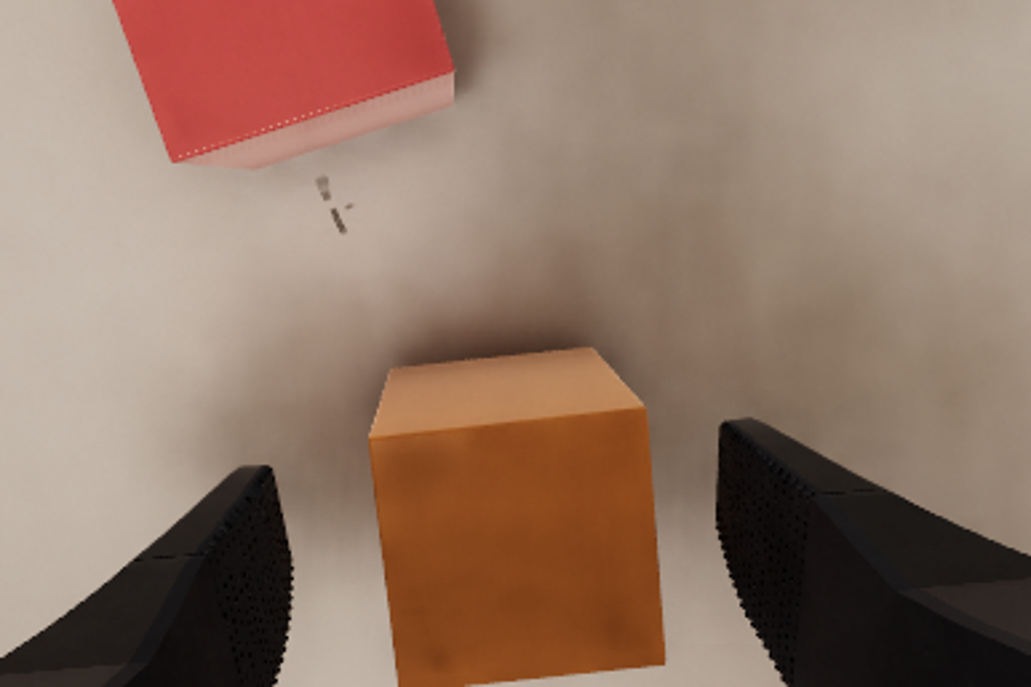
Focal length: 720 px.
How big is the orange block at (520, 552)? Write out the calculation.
Actual size: about 5.3 cm
Opposite edges: (500, 355), (534, 678)
Size in the image = sqrt((534 - 500)^2 + (678 - 355)^2) = 325 px
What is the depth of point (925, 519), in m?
0.081
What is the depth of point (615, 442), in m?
0.102
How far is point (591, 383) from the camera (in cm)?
11.5
